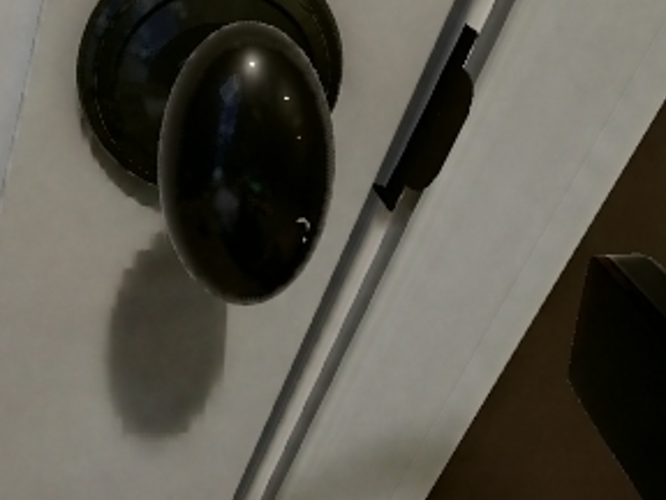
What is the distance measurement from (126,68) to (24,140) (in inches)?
1.45

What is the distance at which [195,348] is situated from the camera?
225 mm

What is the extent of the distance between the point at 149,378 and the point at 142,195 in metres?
0.068

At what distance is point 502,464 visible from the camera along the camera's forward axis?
11.89 inches

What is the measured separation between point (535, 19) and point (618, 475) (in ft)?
0.721

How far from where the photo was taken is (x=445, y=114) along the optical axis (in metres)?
0.192

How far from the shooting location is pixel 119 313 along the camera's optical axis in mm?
209

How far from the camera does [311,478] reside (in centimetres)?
26.5

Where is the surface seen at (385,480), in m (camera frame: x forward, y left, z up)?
(0.268, -0.017, -0.080)

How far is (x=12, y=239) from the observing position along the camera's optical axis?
18.5 centimetres

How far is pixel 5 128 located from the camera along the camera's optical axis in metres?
0.169

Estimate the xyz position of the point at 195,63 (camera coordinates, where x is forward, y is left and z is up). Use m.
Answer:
(0.115, 0.024, 0.033)

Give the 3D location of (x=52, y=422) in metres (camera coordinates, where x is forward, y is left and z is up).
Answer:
(0.226, 0.092, -0.055)

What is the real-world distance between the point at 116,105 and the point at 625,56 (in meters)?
0.136

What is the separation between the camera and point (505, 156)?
8.07 inches

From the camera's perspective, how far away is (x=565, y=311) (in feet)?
0.858
